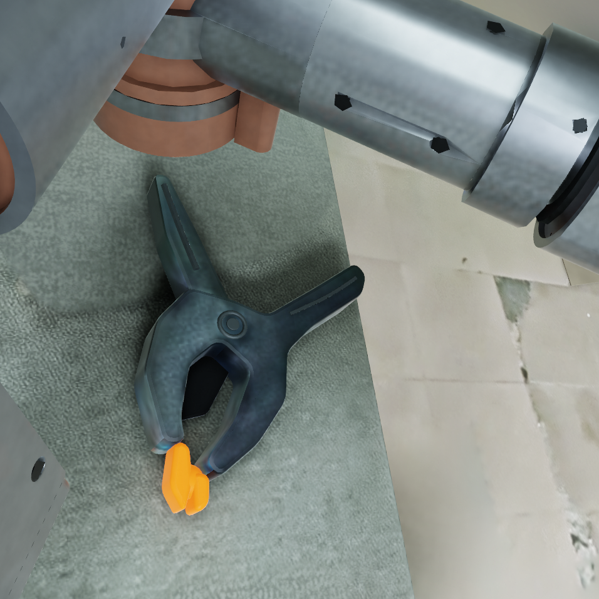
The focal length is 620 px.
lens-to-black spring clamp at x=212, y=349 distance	11.1 in
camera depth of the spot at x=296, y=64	6.4 in
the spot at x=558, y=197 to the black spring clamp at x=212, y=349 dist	6.6 in
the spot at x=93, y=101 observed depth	3.8 in
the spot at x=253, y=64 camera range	6.6 in
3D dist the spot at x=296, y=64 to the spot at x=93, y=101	3.1 in
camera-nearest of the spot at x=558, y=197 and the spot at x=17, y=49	The spot at x=17, y=49
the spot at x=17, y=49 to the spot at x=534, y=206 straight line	5.1 in
